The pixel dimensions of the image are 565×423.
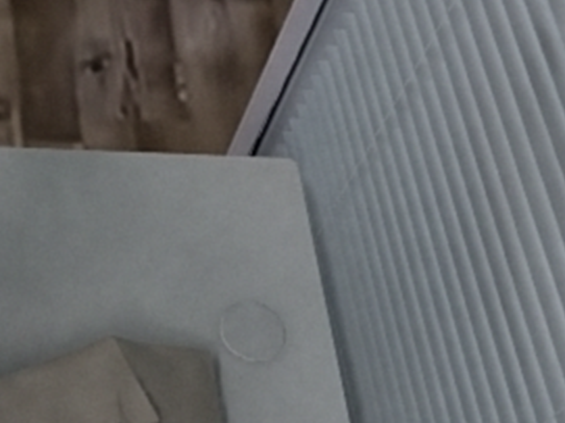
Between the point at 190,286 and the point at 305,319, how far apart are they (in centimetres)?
11.1

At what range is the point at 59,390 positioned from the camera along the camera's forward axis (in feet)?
3.415

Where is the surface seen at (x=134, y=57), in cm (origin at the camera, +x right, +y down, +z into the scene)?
(-26.9, -28.0, 235.7)

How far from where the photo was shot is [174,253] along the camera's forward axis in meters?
1.207

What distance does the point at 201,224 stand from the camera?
123.5 cm

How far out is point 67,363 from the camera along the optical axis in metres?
1.056

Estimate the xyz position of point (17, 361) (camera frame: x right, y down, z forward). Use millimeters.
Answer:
(-227, 129, 1096)

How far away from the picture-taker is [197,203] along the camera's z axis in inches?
49.11

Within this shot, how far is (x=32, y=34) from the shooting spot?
2.319 meters

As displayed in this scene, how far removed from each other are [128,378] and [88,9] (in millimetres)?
1437

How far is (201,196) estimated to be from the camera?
1.253 metres

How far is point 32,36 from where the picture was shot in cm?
231.6

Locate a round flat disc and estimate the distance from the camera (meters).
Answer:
[247,328], 1.182 meters
